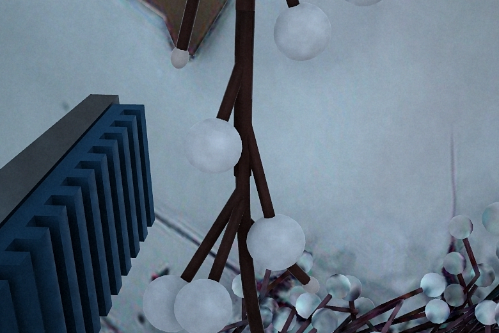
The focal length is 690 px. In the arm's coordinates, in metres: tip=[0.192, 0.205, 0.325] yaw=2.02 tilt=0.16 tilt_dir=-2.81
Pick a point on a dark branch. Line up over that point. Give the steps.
Dark branch: at (276, 238)
Where the gripper would land: (323, 39)
Error right in the picture ≈ -0.011 m
Error up in the picture ≈ -0.023 m
Picture right, in the arm's axes = (cos(yaw), sin(yaw)) = (cos(2.02), sin(2.02)) = (-0.434, 0.901)
Picture up, in the arm's axes = (-sin(yaw), cos(yaw)) = (-0.901, -0.434)
Move = error right · picture right + error up · picture up = -0.011 · (-0.434, 0.901) + (-0.023) · (-0.901, -0.434) = (0.025, 0.000) m
New position = tip + move = (0.192, 0.205) + (0.025, 0.000) = (0.217, 0.205) m
Distance to move = √(0.025² + 0.000²) = 0.025 m
Lined up already (within 0.02 m)? 0.025 ≥ 0.02, so no
